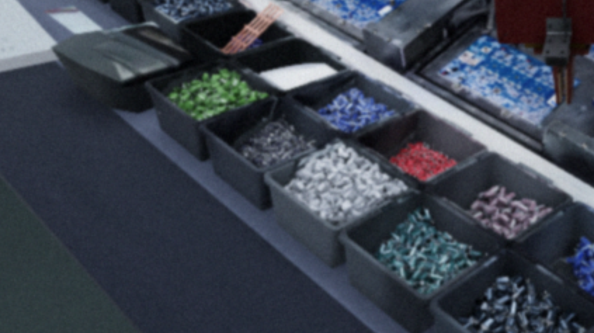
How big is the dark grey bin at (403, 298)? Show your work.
True span ~ 12.7 cm
Edge pixels: (368, 298), (452, 207)
Apparent span = sqrt((452 - 368)**2 + (298 - 207)**2) = 124 px
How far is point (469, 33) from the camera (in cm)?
102.5
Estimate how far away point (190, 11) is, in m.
1.092
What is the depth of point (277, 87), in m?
0.916
